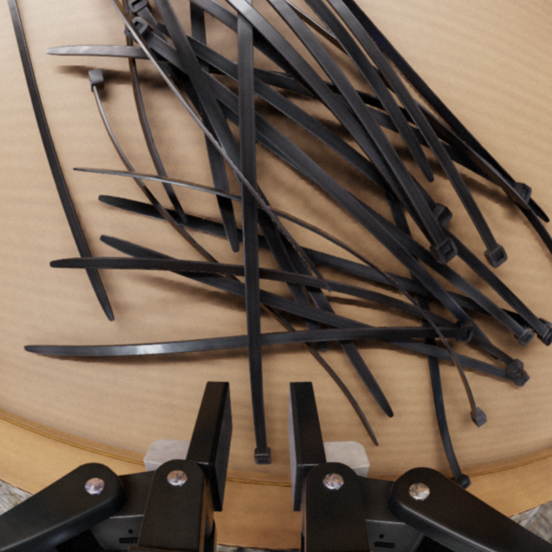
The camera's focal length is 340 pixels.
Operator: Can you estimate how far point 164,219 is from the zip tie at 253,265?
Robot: ~4.0 cm
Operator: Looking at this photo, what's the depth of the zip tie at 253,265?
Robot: ~10.3 cm
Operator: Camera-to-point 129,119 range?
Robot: ~10.8 cm
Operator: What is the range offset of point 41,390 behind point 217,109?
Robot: ~4.7 cm
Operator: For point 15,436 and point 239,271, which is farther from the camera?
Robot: point 15,436
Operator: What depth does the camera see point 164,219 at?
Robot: ~11.7 cm
